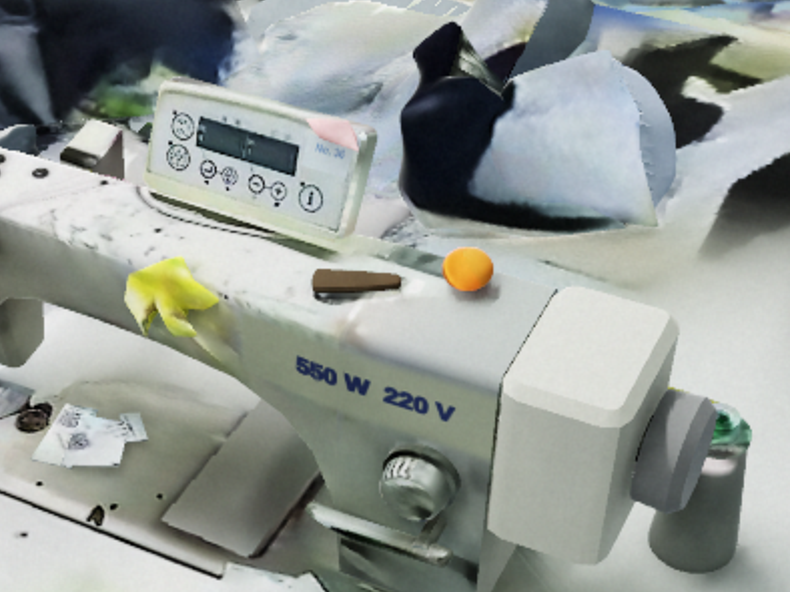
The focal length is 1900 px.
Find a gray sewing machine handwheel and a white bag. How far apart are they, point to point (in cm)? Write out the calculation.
Gray sewing machine handwheel: pixel (684, 450), depth ~ 119.9 cm
White bag: pixel (588, 115), depth ~ 161.6 cm
Offset in the image plane ~ 31.0 cm
Depth offset = 161.6 - 119.9 = 41.7 cm
Total distance = sqrt(offset in the image plane**2 + depth offset**2) = sqrt(31.0**2 + 41.7**2) = 52.0 cm
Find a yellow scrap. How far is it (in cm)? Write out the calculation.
Pixel: (171, 275)
Opposite edges: (151, 265), (192, 336)
Size in pixels = sqrt((192 - 151)**2 + (336 - 265)**2) = 82 px
Physical size ~ 5.7 cm
Depth = focal length * physical size / size in pixels = 1900 * 5.7 / 82 = 132.1 cm
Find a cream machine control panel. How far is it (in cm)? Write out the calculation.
Pixel: (201, 123)
Opposite edges: (242, 216), (272, 100)
Size in pixels = sqrt((272 - 242)**2 + (216 - 100)**2) = 120 px
Physical size ~ 8.2 cm
Depth = focal length * physical size / size in pixels = 1900 * 8.2 / 120 = 129.8 cm
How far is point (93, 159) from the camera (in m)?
1.40
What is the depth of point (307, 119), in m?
1.26
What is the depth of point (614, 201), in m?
1.66
